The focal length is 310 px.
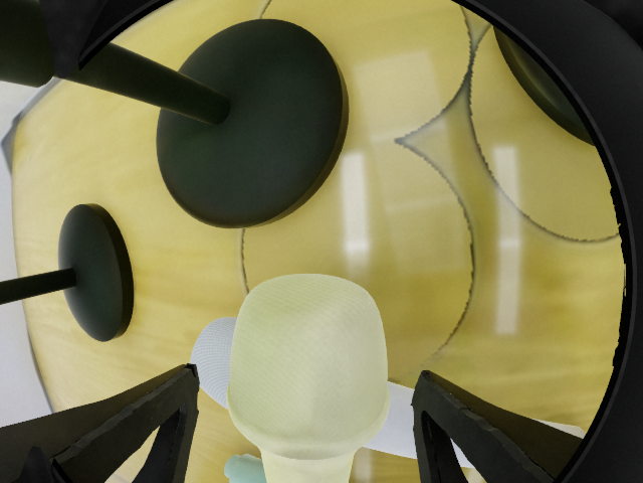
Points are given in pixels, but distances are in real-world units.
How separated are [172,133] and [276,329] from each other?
13.4cm

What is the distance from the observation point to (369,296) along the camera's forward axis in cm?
8.3

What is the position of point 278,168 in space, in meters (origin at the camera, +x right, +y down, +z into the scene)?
(-0.019, -0.032, 0.134)

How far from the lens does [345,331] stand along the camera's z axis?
0.225 feet

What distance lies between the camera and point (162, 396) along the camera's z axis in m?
0.066

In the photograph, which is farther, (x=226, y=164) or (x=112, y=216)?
(x=112, y=216)

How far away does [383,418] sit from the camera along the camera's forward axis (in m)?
0.077

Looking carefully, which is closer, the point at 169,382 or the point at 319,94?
the point at 169,382

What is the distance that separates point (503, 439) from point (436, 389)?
0.031 metres

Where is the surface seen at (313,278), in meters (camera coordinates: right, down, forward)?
(-0.002, 0.011, 0.092)

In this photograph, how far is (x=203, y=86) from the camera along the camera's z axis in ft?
0.370

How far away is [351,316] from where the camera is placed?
71 millimetres

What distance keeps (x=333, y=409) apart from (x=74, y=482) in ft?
0.190

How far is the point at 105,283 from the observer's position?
18.6cm

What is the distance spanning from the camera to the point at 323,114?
0.127 metres

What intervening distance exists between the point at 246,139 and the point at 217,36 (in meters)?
0.073

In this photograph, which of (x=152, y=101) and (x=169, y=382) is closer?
(x=169, y=382)
